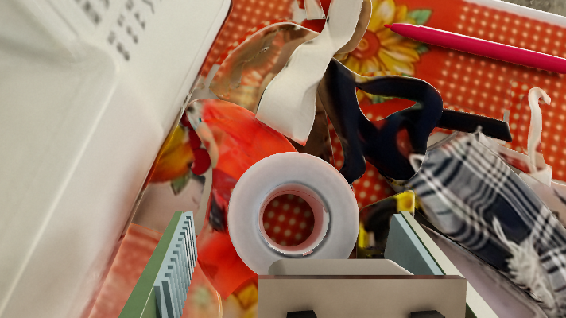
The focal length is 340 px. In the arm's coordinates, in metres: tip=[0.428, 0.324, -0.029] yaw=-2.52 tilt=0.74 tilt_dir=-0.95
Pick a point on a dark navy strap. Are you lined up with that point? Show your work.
Dark navy strap: pixel (405, 132)
Where the gripper would land, going straight down: (283, 247)
Offset right in the image ≈ 0.078 m
Offset up in the image ≈ 0.073 m
Image right, in the arm's axes = (cos(yaw), sin(yaw)) = (cos(-2.52), sin(-2.52)) = (-0.813, -0.582)
Image up, in the arm's axes = (-sin(yaw), cos(yaw)) = (0.582, -0.813)
Move = offset right * image right + offset up * image up = 0.078 * (-0.813, -0.582) + 0.073 * (0.582, -0.813) = (-0.021, -0.105) m
New position = tip + move = (0.428, 0.324) + (-0.021, -0.105) = (0.407, 0.219) m
Distance to move = sqrt((-0.021)^2 + (-0.105)^2) = 0.107 m
Lined up (within 0.02 m)? 0.107 >= 0.02, so no
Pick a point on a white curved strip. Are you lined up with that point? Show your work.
White curved strip: pixel (534, 166)
Where the gripper would land, going straight down: (283, 247)
Offset right in the image ≈ 0.157 m
Offset up in the image ≈ 0.050 m
Image right, in the arm's axes = (cos(yaw), sin(yaw)) = (cos(-2.52), sin(-2.52)) = (-0.813, -0.582)
Image up, in the arm's axes = (-sin(yaw), cos(yaw)) = (0.582, -0.813)
Move = offset right * image right + offset up * image up = 0.157 * (-0.813, -0.582) + 0.050 * (0.582, -0.813) = (-0.099, -0.132) m
New position = tip + move = (0.428, 0.324) + (-0.099, -0.132) = (0.329, 0.192) m
Distance to move = sqrt((-0.099)^2 + (-0.132)^2) = 0.165 m
Lined up (within 0.02 m)? 0.165 >= 0.02, so no
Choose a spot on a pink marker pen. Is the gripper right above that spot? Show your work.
Pink marker pen: pixel (516, 55)
Where the gripper would land, going straight down: (283, 247)
Offset right in the image ≈ 0.158 m
Offset up in the image ≈ 0.129 m
Image right, in the arm's axes = (cos(yaw), sin(yaw)) = (cos(-2.52), sin(-2.52)) = (-0.813, -0.582)
Image up, in the arm's axes = (-sin(yaw), cos(yaw)) = (0.582, -0.813)
Move = offset right * image right + offset up * image up = 0.158 * (-0.813, -0.582) + 0.129 * (0.582, -0.813) = (-0.053, -0.197) m
New position = tip + move = (0.428, 0.324) + (-0.053, -0.197) = (0.375, 0.127) m
Distance to move = sqrt((-0.053)^2 + (-0.197)^2) = 0.204 m
Lined up (within 0.02 m)? 0.204 >= 0.02, so no
